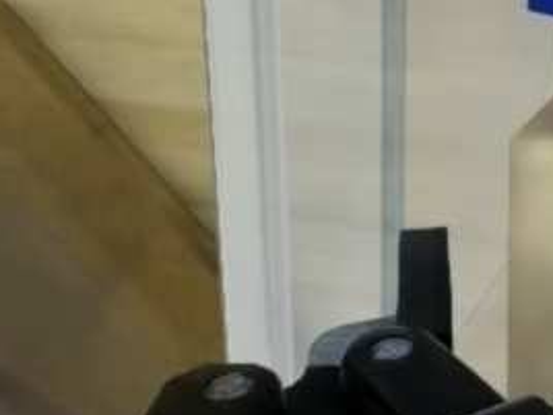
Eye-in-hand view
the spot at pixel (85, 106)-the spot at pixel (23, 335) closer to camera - the spot at pixel (23, 335)
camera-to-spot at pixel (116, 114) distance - 33 cm
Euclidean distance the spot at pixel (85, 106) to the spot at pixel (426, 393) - 24 cm
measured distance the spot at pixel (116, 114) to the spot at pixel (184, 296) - 7 cm
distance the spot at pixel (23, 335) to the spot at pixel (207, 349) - 6 cm
